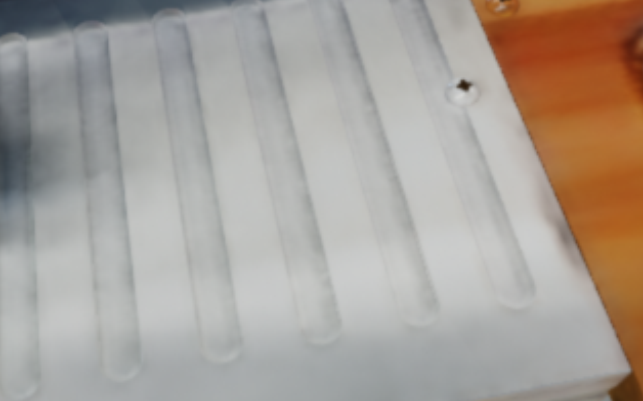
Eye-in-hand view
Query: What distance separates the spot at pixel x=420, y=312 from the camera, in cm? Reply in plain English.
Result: The camera is separated from the spot at pixel x=420, y=312 by 14.2 cm.
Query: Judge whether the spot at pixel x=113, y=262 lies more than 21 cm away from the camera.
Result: no
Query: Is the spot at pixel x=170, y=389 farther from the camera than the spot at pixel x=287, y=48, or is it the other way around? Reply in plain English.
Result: Of the spot at pixel x=170, y=389 and the spot at pixel x=287, y=48, the more remote from the camera is the spot at pixel x=287, y=48.
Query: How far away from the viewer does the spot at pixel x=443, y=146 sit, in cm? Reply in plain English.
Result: The spot at pixel x=443, y=146 has a depth from the camera of 16.3 cm.
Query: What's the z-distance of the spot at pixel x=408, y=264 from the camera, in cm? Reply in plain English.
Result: The estimated depth of the spot at pixel x=408, y=264 from the camera is 14.8 cm.
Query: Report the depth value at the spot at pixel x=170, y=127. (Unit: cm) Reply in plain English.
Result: The spot at pixel x=170, y=127 has a depth from the camera of 16.4 cm.
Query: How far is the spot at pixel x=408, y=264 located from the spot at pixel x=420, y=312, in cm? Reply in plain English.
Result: The actual distance between the spot at pixel x=408, y=264 and the spot at pixel x=420, y=312 is close to 1.0 cm.
